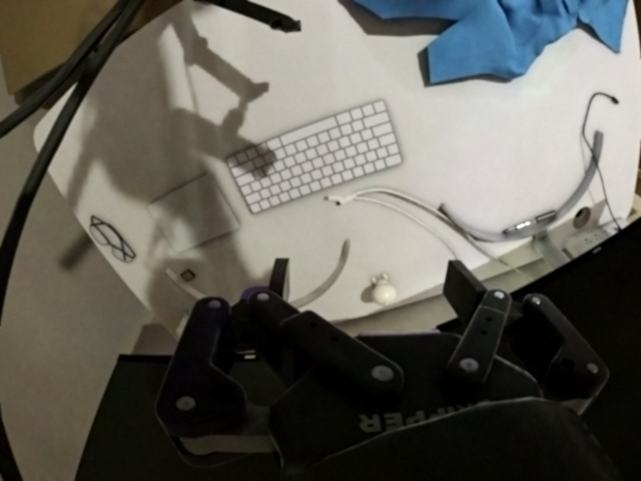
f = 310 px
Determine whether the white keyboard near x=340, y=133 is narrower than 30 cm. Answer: yes
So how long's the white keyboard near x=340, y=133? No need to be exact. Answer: 28 cm
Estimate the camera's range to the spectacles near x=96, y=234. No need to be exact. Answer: 56 cm
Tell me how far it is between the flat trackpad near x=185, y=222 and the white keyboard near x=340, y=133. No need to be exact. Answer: 33 cm
